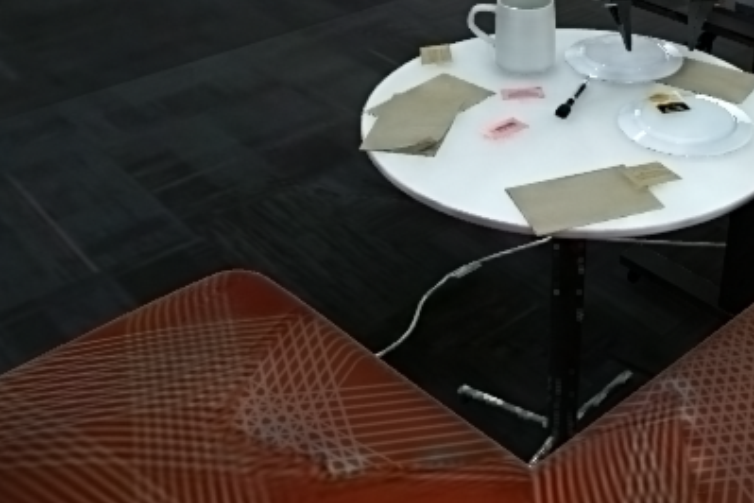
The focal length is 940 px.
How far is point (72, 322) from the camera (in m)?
2.013
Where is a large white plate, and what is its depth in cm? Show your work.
Position in the image: (635, 63)
Edges: (565, 58), (681, 58)
Span in pixels = 681 - 565 = 116 px
Actual span ≈ 18.4 cm
Distance from the camera = focal length · actual span / span in pixels = 940 · 18.4 / 116 = 149.1 cm
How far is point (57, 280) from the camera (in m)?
2.136
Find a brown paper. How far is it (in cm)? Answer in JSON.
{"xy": [737, 87], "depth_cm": 140.2}
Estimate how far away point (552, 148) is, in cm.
124.5
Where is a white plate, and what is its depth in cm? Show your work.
Position in the image: (736, 127)
Edges: (617, 124), (752, 124)
Span in pixels = 752 - 617 = 135 px
Actual span ≈ 18.6 cm
Distance from the camera = focal length · actual span / span in pixels = 940 · 18.6 / 135 = 129.5 cm
